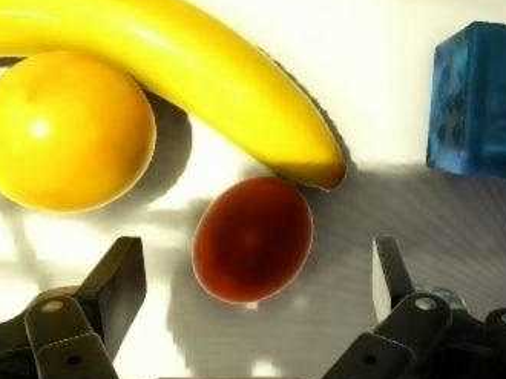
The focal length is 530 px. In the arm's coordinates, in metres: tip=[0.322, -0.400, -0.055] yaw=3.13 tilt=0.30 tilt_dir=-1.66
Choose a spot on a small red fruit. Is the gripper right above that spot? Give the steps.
Small red fruit: at (258, 247)
Spot straight below the gripper: (262, 246)
Gap right in the image ≈ -0.001 m
Gap up in the image ≈ 0.000 m
Image right, in the arm's axes = (cos(yaw), sin(yaw)) = (cos(3.13), sin(3.13)) = (-1.000, 0.012)
Image up, in the arm's axes = (-sin(yaw), cos(yaw)) = (-0.012, -1.000)
Move = gap right × image right + gap up × image up = -0.001 × (-1.000, 0.012) + 0.000 × (-0.012, -1.000) = (0.001, 0.000) m
Goal = tip + move = (0.322, -0.400) + (0.001, 0.000) = (0.323, -0.400) m
Length of the move = √(0.001² + 0.000²) = 0.001 m
Lined up (within 0.02 m)? 0.001 < 0.02, so yes
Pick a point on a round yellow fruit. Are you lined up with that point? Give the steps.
Round yellow fruit: at (82, 126)
Spot straight below the gripper: (262, 246)
Gap right in the image ≈ -0.057 m
Gap up in the image ≈ 0.042 m
Image right, in the arm's axes = (cos(yaw), sin(yaw)) = (cos(3.13), sin(3.13)) = (-1.000, 0.012)
Image up, in the arm's axes = (-sin(yaw), cos(yaw)) = (-0.012, -1.000)
Move = gap right × image right + gap up × image up = -0.057 × (-1.000, 0.012) + 0.042 × (-0.012, -1.000) = (0.056, -0.043) m
Goal = tip + move = (0.322, -0.400) + (0.056, -0.043) = (0.378, -0.443) m
Length of the move = √(0.056² + (-0.043)²) = 0.071 m
Lined up (within 0.02 m)? 0.071 ≥ 0.02, so no
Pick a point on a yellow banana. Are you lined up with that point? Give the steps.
Yellow banana: at (82, 0)
Spot straight below the gripper: (262, 246)
Gap right in the image ≈ -0.065 m
Gap up in the image ≈ 0.089 m
Image right, in the arm's axes = (cos(yaw), sin(yaw)) = (cos(3.13), sin(3.13)) = (-1.000, 0.012)
Image up, in the arm's axes = (-sin(yaw), cos(yaw)) = (-0.012, -1.000)
Move = gap right × image right + gap up × image up = -0.065 × (-1.000, 0.012) + 0.089 × (-0.012, -1.000) = (0.064, -0.090) m
Goal = tip + move = (0.322, -0.400) + (0.064, -0.090) = (0.386, -0.490) m
Length of the move = √(0.064² + (-0.090)²) = 0.110 m
Lined up (within 0.02 m)? 0.110 ≥ 0.02, so no
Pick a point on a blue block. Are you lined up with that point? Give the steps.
Blue block: at (497, 75)
Spot straight below the gripper: (262, 246)
Gap right in the image ≈ 0.081 m
Gap up in the image ≈ 0.059 m
Image right, in the arm's axes = (cos(yaw), sin(yaw)) = (cos(3.13), sin(3.13)) = (-1.000, 0.012)
Image up, in the arm's axes = (-sin(yaw), cos(yaw)) = (-0.012, -1.000)
Move = gap right × image right + gap up × image up = 0.081 × (-1.000, 0.012) + 0.059 × (-0.012, -1.000) = (-0.082, -0.058) m
Goal = tip + move = (0.322, -0.400) + (-0.082, -0.058) = (0.240, -0.458) m
Length of the move = √((-0.082)² + (-0.058)²) = 0.100 m
Lined up (within 0.02 m)? 0.100 ≥ 0.02, so no
